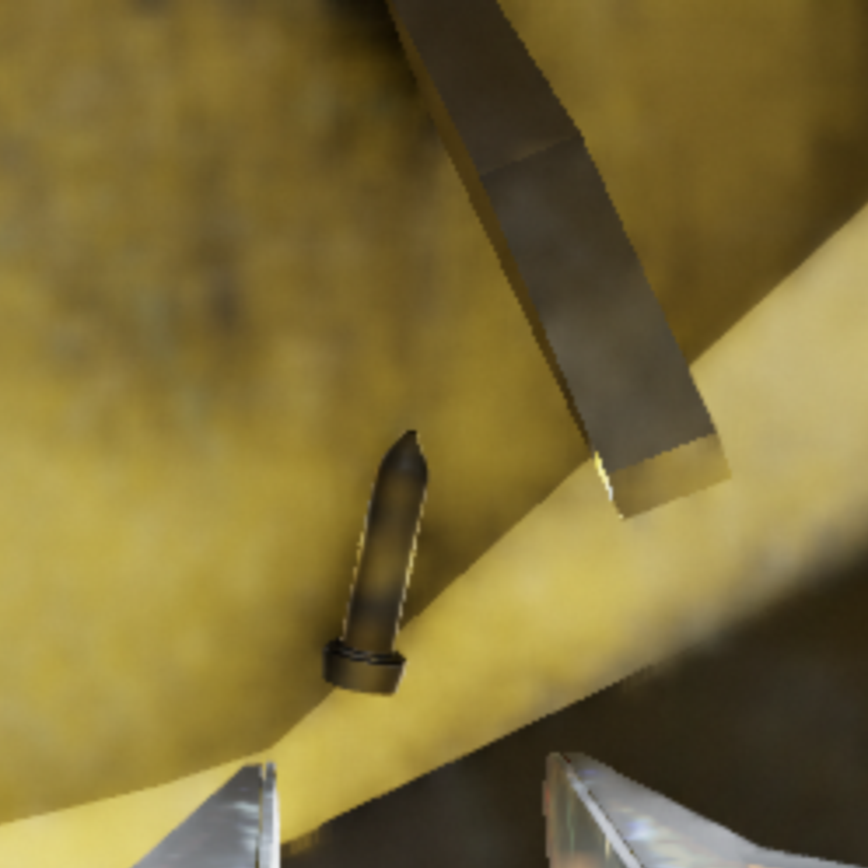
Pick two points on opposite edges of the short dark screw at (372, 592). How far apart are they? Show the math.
True size ≈ 2.1 cm
Opposite edges: (360, 692), (391, 448)
Size in pixels = √((391 − 360)² + (692 − 448)²) = 246 px
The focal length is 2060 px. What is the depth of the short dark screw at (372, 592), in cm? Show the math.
Distance = focal length × true size ÷ size in pixels = 2060 × 2.1 ÷ 246 = 17.6 cm
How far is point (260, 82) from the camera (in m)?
0.159
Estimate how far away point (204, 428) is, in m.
0.170
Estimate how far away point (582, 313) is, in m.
0.110
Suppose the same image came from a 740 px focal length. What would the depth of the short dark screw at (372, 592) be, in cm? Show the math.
Distance = focal length × true size ÷ size in pixels = 740 × 2.1 ÷ 246 = 6.3 cm
